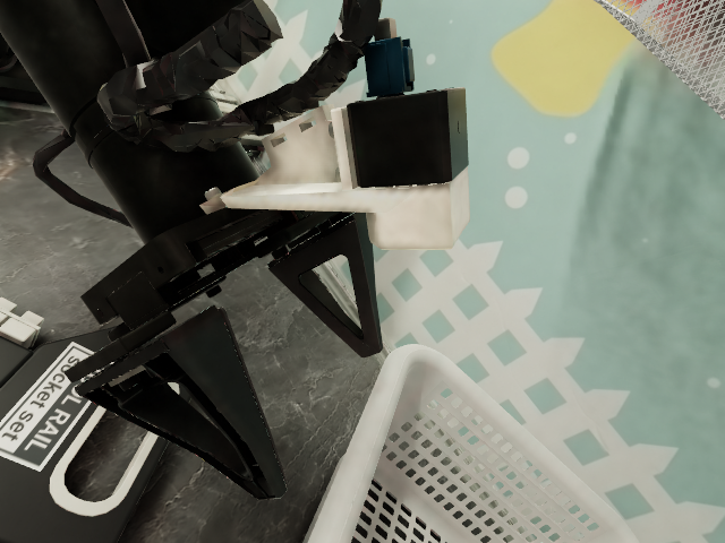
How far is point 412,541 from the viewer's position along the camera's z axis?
12.93 inches

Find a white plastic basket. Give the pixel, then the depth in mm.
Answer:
[410, 375], 302 mm

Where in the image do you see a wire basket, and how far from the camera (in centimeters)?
(641,15), 32.2 centimeters

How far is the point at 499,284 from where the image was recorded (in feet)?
1.456

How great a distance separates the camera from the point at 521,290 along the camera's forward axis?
0.432 metres

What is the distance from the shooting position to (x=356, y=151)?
13.1 cm

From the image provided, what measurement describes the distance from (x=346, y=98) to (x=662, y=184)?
13.23 inches

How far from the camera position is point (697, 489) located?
0.379 metres

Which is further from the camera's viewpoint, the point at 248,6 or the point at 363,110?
the point at 363,110

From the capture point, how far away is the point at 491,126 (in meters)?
0.422

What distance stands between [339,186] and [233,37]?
5.7 centimetres

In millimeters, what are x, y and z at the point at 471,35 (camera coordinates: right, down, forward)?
(107, -232, 418)

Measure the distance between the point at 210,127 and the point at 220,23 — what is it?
6.1cm

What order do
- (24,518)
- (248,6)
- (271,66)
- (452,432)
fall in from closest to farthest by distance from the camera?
(248,6), (24,518), (452,432), (271,66)

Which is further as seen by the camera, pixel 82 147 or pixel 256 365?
pixel 256 365

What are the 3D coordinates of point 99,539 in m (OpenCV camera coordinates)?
(-0.123, 0.125, 0.199)

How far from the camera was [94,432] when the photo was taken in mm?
241

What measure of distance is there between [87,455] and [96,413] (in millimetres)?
25

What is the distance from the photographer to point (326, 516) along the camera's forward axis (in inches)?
7.20
